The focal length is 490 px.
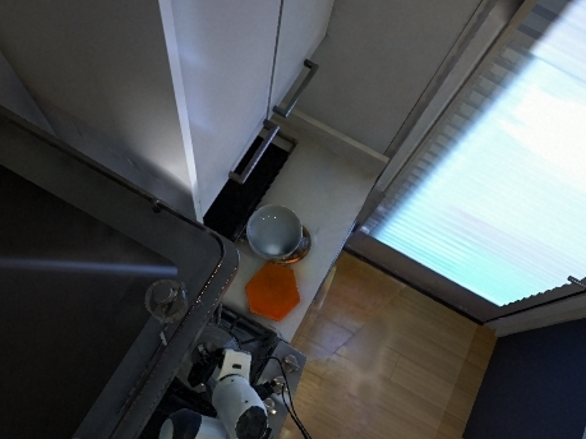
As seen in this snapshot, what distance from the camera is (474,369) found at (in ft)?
8.10

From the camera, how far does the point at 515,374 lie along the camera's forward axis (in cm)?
217.7

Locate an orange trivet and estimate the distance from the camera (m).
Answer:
(273, 286), 1.566 m

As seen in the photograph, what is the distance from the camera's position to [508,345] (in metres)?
2.38

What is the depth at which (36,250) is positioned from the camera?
1.867 ft

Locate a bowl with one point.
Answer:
[267, 236]

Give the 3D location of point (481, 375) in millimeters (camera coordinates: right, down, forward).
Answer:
(959, 794, 2463)

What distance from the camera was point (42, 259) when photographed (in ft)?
1.85

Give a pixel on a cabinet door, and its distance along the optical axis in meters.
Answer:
(308,13), 1.025 meters

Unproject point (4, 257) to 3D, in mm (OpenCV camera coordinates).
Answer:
(-310, 40, 527)

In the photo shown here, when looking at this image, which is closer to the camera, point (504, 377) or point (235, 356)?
point (235, 356)

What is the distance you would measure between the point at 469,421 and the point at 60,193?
2255 mm

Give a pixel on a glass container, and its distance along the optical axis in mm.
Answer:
(174, 303), 662 mm

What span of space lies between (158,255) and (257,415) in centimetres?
40.5

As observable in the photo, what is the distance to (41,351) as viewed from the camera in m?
0.59

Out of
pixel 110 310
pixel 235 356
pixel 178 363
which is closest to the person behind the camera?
pixel 110 310

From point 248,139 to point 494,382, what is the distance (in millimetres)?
1868

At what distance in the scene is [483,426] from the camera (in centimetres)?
220.2

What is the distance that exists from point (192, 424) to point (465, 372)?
1.90 m

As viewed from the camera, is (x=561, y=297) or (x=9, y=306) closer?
(x=9, y=306)

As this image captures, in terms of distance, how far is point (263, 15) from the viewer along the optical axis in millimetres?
782
